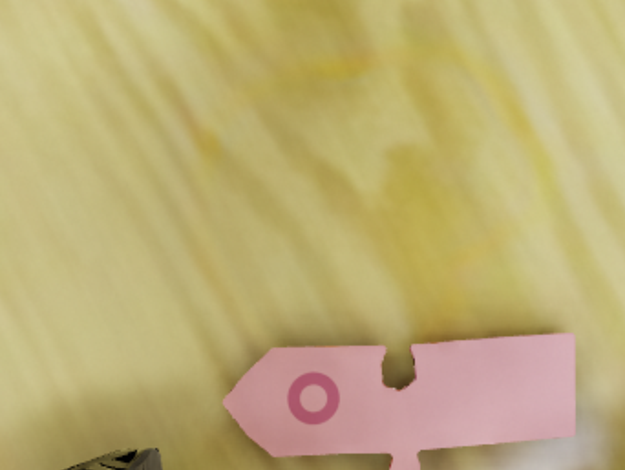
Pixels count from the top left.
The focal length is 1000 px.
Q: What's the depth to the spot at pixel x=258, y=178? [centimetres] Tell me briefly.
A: Looking through the camera, the spot at pixel x=258, y=178 is about 20.7 centimeters away.
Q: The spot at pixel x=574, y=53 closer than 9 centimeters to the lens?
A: No
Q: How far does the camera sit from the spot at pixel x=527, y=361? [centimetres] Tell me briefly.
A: Looking through the camera, the spot at pixel x=527, y=361 is about 19.0 centimeters away.
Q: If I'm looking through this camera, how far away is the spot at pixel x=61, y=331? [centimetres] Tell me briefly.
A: The depth of the spot at pixel x=61, y=331 is 20.5 centimeters.
